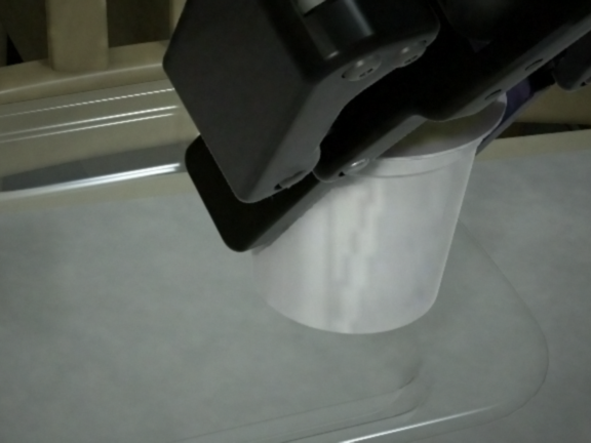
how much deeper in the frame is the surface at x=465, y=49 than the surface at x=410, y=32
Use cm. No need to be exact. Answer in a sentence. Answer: Taking the surface at x=410, y=32 as the reference, the surface at x=465, y=49 is farther away by 5 centimeters.
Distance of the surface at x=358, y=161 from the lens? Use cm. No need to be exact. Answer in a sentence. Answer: In camera coordinates, the surface at x=358, y=161 has a depth of 36 centimeters.
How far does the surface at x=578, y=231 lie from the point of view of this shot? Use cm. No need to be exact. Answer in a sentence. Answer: In this image, the depth of the surface at x=578, y=231 is roughly 58 centimeters.
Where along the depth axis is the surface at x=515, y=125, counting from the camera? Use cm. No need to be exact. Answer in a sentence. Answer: The range from the camera to the surface at x=515, y=125 is 192 centimeters.
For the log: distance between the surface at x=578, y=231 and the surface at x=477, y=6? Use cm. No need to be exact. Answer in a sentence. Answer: The surface at x=477, y=6 lies at a distance from the surface at x=578, y=231 of about 26 centimeters.
